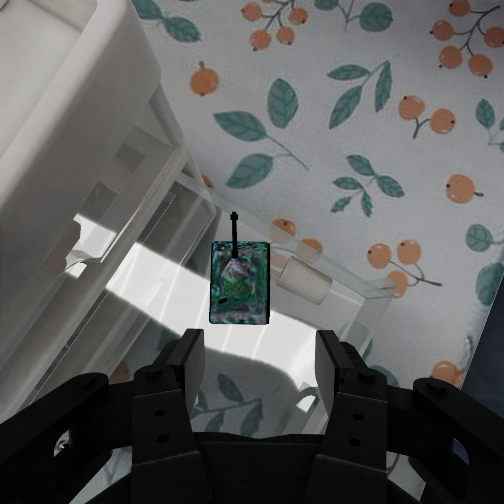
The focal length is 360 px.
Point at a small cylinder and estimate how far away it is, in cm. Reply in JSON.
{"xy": [301, 277], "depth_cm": 19.8}
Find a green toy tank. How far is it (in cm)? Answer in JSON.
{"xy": [230, 304], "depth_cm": 20.1}
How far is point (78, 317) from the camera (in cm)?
16.7
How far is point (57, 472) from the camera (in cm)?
9.5
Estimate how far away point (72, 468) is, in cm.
9.7
